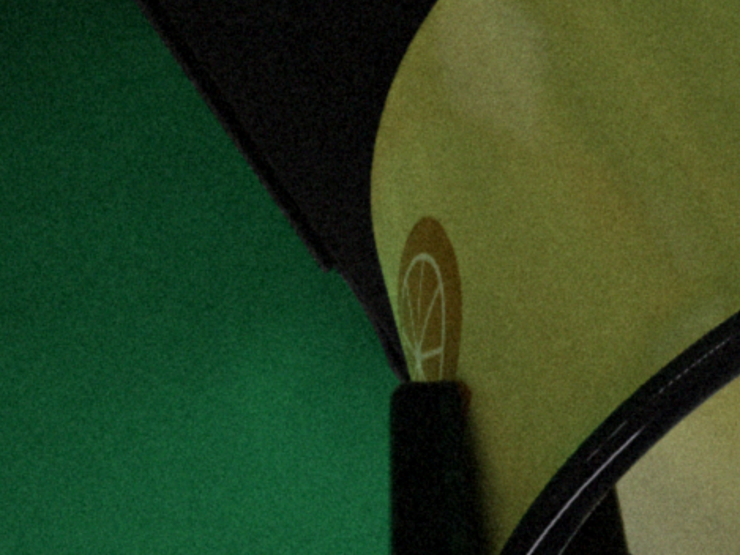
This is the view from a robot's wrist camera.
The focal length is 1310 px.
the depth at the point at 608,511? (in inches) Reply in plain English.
Close to 4.2 inches.
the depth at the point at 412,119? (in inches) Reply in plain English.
Close to 5.8 inches.
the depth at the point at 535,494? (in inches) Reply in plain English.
Close to 4.0 inches.
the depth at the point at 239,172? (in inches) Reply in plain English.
Close to 11.4 inches.
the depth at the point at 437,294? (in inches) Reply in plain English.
Close to 5.1 inches.
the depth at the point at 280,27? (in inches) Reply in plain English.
Close to 7.3 inches.
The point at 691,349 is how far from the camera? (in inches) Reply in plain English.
About 3.5 inches from the camera.
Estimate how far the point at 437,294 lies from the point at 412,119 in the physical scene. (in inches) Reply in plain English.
Looks like 1.0 inches.
